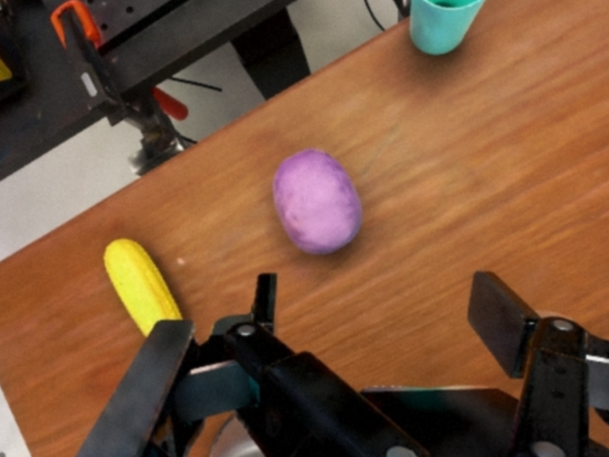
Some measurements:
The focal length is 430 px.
How far is the turquoise cup from the tool's pointing line, up or down, in the wrist camera image?
1) 126 mm down 2) 126 mm up
Answer: 2)
fingertips—the purple rounded toy distance?
1) 111 mm 2) 62 mm
Answer: 1)
How far laterally do the gripper fingers have to travel to be aligned with the turquoise cup?
1) 78 mm to the left 2) 78 mm to the right
Answer: 2)
